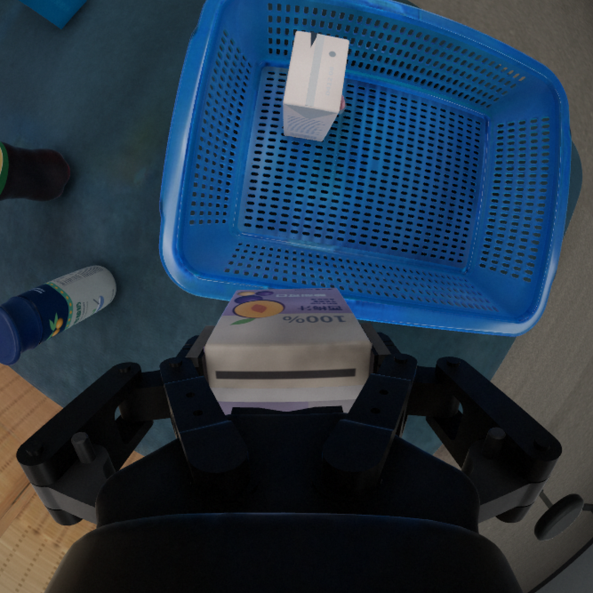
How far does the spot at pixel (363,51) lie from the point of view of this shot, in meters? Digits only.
0.244
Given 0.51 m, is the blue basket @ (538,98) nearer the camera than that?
Yes
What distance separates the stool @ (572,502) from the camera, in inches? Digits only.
38.8
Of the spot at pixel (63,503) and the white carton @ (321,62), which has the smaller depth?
spot at pixel (63,503)
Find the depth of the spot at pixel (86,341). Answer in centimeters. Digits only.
35.7
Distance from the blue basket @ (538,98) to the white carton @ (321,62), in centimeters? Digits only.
23.3
